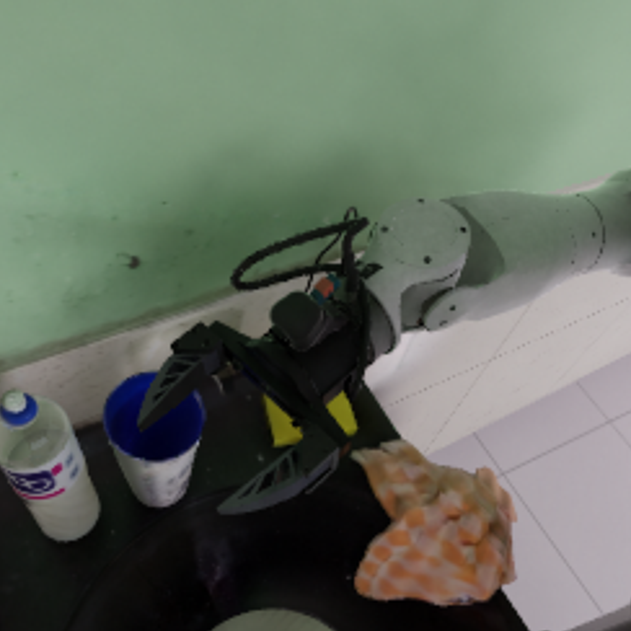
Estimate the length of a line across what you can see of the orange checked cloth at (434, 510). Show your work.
Actual size ≈ 16.1 cm
Edge pixels: (434, 462), (434, 601)
Apparent size = 601 − 462 = 139 px
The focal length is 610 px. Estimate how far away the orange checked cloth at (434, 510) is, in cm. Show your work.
Depth = focal length × actual size / apparent size = 610 × 16.1 / 139 = 70.7 cm
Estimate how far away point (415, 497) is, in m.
0.72
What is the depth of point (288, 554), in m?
0.78
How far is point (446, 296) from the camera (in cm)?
48.9
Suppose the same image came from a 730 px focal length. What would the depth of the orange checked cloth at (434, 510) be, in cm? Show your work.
Depth = focal length × actual size / apparent size = 730 × 16.1 / 139 = 84.6 cm
